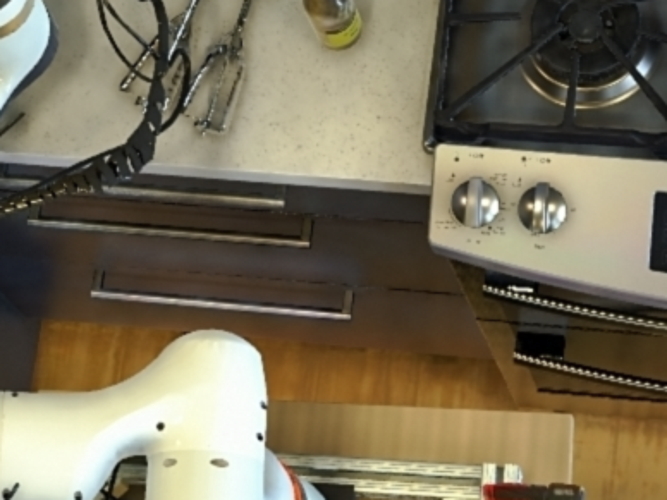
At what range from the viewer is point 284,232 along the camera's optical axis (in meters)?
3.381

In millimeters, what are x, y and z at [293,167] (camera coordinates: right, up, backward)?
(-43, 88, -3085)

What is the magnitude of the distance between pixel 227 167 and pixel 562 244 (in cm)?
37.1

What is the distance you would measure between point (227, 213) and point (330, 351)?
26.56 inches

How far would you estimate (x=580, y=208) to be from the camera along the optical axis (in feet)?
9.855

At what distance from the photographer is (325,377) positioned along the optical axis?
13.007 ft

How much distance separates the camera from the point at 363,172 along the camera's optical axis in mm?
3070

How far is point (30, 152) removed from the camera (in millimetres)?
3139

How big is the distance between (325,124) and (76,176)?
1.432ft

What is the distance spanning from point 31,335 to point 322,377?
1.332 ft

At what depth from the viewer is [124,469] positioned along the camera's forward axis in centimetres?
311.5

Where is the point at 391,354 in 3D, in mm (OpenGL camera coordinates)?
(78, -143, -3958)

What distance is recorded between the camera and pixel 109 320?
3.918 m

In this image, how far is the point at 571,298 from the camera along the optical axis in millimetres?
3267
